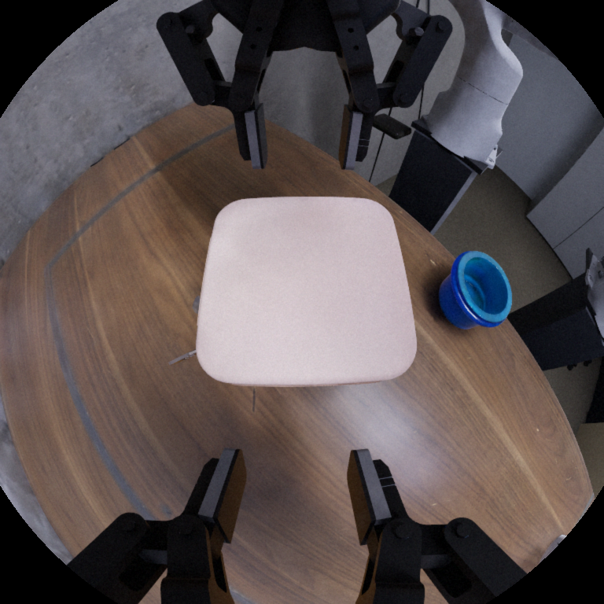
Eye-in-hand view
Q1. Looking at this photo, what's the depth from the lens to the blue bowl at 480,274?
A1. 22.0 cm

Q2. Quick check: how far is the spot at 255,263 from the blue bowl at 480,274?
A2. 24.7 cm

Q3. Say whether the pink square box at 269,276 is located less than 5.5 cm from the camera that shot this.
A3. no

